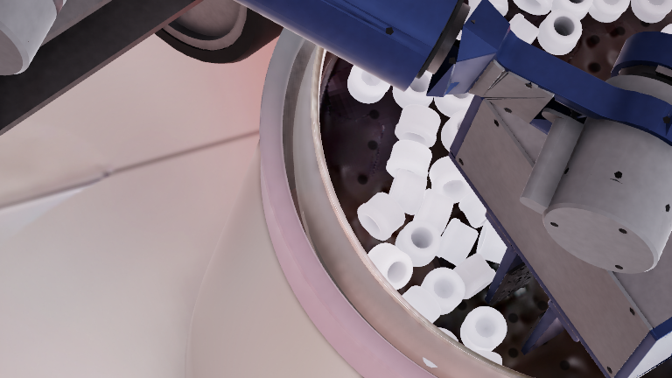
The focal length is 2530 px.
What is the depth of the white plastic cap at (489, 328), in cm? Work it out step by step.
True size ≈ 2.6 cm
Edge pixels: (460, 328), (506, 328)
Apparent size = 506 − 460 = 46 px
Distance = focal length × true size ÷ apparent size = 2530 × 2.6 ÷ 46 = 143.0 cm
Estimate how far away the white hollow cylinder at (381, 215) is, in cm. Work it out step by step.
True size ≈ 2.2 cm
Edge pixels: (367, 201), (395, 230)
Apparent size = √((395 − 367)² + (230 − 201)²) = 40 px
Distance = focal length × true size ÷ apparent size = 2530 × 2.2 ÷ 40 = 139.2 cm
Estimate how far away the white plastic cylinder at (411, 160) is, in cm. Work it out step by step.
True size ≈ 2.3 cm
Edge pixels: (390, 155), (429, 165)
Apparent size = √((429 − 390)² + (165 − 155)²) = 40 px
Distance = focal length × true size ÷ apparent size = 2530 × 2.3 ÷ 40 = 145.5 cm
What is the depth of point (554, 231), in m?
1.102
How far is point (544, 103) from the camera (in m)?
1.099
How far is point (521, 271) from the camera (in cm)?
137.6
